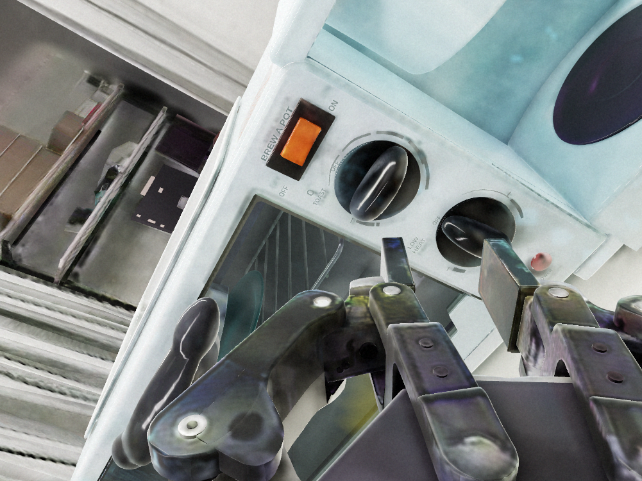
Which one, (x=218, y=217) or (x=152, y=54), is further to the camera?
(x=152, y=54)

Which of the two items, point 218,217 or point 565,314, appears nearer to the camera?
point 565,314

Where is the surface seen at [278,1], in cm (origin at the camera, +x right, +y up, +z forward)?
(-10.0, 55.5, 110.0)

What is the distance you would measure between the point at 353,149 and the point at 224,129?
0.184 metres

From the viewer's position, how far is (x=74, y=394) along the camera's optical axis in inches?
66.90

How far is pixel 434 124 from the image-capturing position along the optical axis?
8.43 inches

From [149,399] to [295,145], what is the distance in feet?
0.451

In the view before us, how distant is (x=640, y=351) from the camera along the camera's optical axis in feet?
0.372

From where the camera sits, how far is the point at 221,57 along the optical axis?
1.236m

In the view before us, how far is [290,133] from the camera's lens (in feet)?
0.618

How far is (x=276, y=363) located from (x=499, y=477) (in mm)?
47

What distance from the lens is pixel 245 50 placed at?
117.8 cm

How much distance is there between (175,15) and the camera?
3.725ft

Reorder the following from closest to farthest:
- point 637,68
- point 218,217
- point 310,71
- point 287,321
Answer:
point 287,321
point 310,71
point 218,217
point 637,68

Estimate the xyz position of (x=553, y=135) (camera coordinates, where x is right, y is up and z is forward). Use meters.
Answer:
(0.136, 0.061, 0.277)

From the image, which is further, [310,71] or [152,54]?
[152,54]

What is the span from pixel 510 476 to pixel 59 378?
1941mm

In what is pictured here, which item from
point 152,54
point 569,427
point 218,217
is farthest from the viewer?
point 152,54

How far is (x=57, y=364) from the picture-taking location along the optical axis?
1.783m

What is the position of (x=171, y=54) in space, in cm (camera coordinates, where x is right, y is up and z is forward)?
(-38.5, 47.9, 121.7)

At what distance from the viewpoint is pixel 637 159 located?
0.214 m

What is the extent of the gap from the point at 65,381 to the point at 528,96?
1.838m
